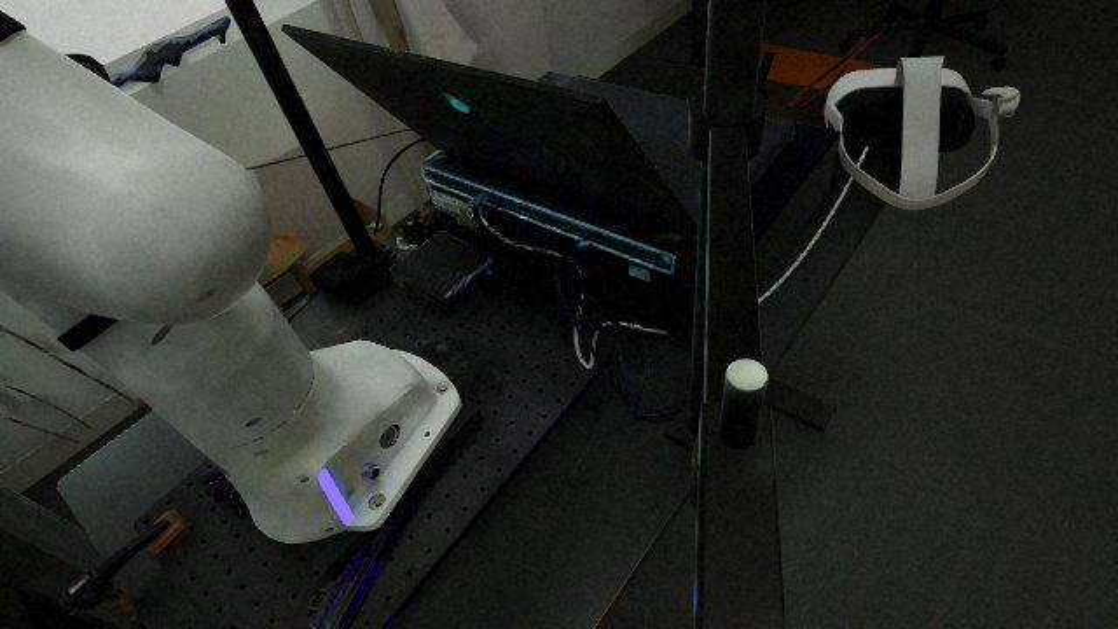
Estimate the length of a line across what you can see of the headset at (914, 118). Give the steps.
Actual size ≈ 19.4 cm
Endpoints: (880, 197), (942, 56)
Size in pixels = √((942 − 880)² + (197 − 56)²) = 154 px
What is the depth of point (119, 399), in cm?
170.5
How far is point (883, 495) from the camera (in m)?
1.302
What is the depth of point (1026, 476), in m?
1.290
